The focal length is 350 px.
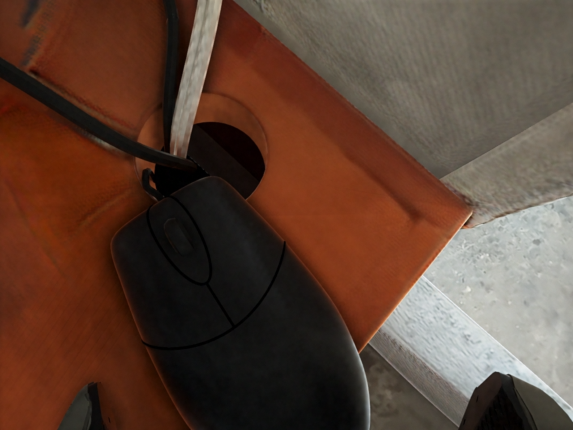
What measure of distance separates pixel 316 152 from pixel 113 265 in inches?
3.63

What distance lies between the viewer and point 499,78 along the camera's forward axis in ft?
0.330

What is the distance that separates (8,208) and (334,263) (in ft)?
0.418

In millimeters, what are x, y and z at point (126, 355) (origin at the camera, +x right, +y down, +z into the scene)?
(-58, 51, 129)

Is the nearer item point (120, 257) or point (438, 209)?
point (120, 257)

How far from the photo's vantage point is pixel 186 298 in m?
0.103

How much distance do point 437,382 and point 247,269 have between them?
23.77 inches

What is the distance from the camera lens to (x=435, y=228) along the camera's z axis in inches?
5.87

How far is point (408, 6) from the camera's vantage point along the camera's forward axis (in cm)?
10.4

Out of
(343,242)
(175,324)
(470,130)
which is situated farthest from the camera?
(343,242)

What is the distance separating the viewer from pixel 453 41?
0.335 feet

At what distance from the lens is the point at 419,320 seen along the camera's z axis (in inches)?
20.72

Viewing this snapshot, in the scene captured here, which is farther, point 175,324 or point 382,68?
point 382,68

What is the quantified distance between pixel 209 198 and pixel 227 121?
0.071m

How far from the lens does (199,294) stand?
0.103m

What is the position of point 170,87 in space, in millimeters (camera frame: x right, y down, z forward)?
(-46, -51, 142)

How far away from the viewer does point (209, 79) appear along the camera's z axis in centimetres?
15.3
